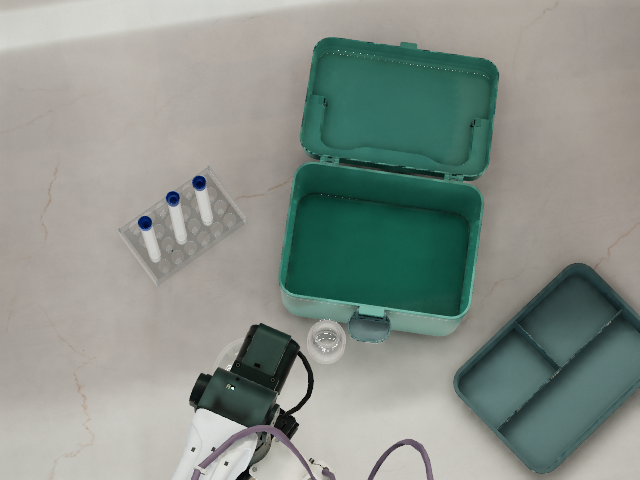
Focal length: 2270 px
**Guess how far the grey green divided tray at x=565, y=389 is from the lens. Measure in cm.**
Roughly 259 cm from the viewpoint.

**Give the 3D distance separating the grey green divided tray at x=565, y=389 and the green toolbox at x=418, y=226. Measure in cm.**
About 25 cm, straight-line.

**distance camera pixel x=432, y=370
Measure in cm.**
Pixel x=432, y=370 sits about 260 cm away.

**How much is the distance from the small clear container at x=319, y=337 to pixel x=97, y=150 in cm?**
I'd say 34 cm.

